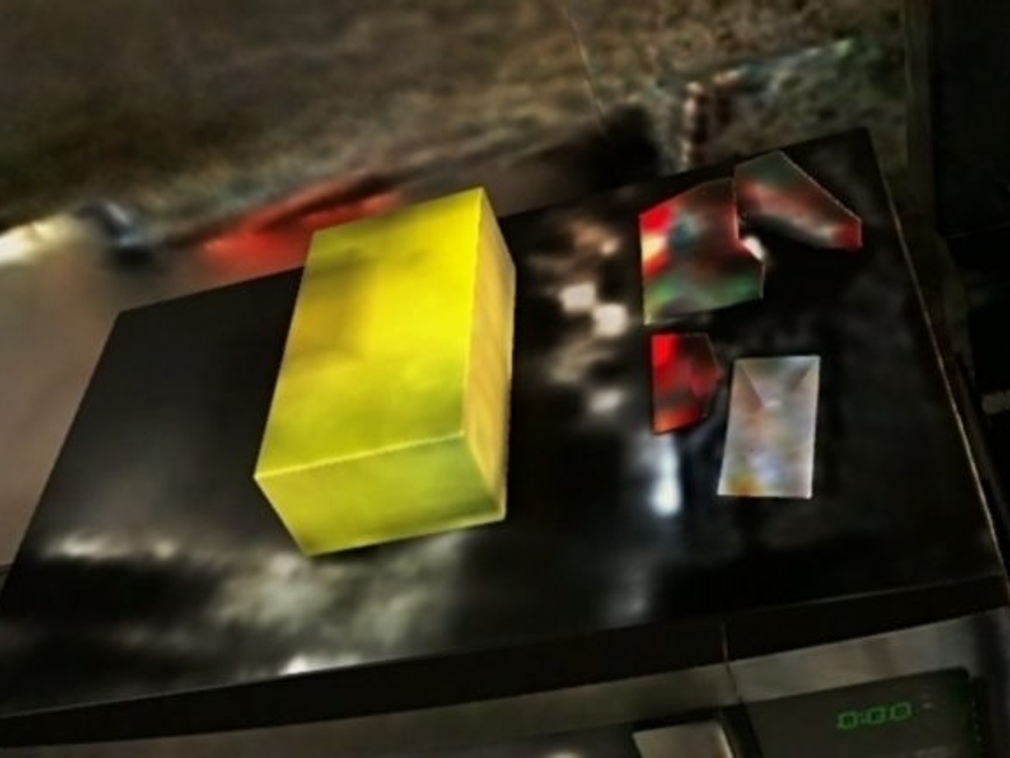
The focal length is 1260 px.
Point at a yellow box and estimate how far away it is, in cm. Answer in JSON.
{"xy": [404, 367], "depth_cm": 53.3}
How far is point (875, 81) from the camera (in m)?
0.74
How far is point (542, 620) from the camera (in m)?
0.48
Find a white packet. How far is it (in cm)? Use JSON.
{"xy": [770, 395], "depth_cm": 51.9}
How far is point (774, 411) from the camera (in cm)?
51.2
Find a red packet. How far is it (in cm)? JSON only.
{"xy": [688, 358], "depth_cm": 55.0}
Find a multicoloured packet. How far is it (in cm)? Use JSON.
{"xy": [681, 251], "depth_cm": 60.6}
